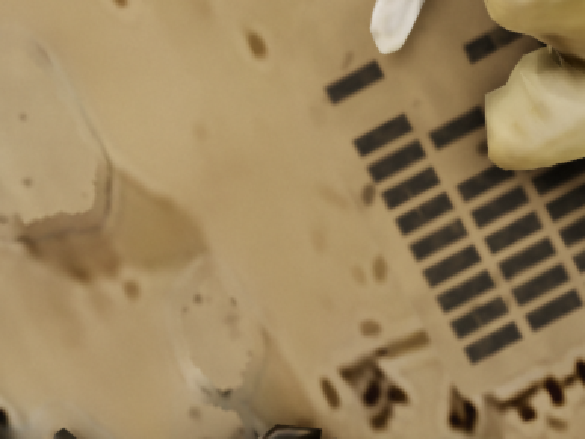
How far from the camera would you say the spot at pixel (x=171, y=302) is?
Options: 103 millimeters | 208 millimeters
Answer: 103 millimeters
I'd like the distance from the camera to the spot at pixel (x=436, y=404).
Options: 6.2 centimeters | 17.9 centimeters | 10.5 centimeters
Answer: 10.5 centimeters
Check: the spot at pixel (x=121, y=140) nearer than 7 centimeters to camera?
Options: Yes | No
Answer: No
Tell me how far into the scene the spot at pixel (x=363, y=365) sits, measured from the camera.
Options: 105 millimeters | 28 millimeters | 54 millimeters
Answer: 105 millimeters
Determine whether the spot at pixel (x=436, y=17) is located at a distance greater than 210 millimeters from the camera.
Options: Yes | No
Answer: No
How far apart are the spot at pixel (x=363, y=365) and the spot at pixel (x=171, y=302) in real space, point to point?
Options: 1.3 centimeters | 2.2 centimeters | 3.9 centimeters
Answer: 3.9 centimeters
